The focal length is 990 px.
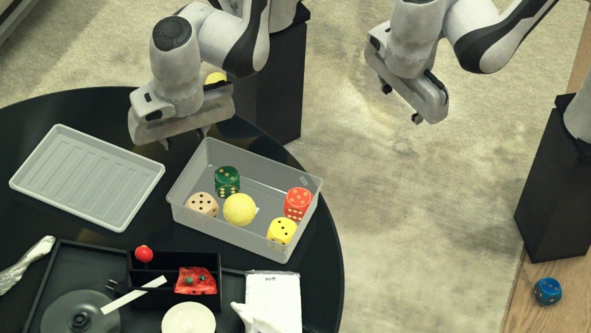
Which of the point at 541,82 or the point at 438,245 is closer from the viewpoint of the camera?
the point at 438,245

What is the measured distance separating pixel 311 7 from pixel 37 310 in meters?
1.444

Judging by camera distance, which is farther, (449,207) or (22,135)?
(449,207)

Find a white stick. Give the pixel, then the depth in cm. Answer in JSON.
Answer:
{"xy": [126, 298], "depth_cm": 174.3}

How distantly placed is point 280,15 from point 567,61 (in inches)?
39.71

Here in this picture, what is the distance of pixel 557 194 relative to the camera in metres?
2.206

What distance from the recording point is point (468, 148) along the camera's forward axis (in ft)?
8.604

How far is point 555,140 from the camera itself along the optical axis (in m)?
2.174

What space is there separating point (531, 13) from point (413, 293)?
3.076 feet

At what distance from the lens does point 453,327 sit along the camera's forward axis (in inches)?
90.23

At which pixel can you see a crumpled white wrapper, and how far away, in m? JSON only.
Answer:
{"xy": [17, 269], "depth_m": 1.857}

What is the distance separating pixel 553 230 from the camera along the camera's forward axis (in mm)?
2304

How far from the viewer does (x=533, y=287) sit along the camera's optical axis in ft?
7.789

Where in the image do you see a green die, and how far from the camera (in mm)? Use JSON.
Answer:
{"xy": [228, 184], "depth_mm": 1942}

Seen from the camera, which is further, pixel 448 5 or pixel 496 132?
pixel 496 132

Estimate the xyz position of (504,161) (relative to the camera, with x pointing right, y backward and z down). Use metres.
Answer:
(0.550, -2.600, -0.013)

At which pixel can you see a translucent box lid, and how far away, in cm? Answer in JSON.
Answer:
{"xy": [104, 190], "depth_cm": 198.3}

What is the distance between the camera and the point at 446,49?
9.341ft

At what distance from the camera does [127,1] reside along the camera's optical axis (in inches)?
115.16

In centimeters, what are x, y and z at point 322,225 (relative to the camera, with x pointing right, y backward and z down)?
(5.3, -195.2, 11.6)

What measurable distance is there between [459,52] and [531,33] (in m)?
1.355

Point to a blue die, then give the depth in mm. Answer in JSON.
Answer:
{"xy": [544, 294], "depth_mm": 2310}

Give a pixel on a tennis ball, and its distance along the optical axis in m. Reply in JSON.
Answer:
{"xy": [242, 203], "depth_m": 1.898}
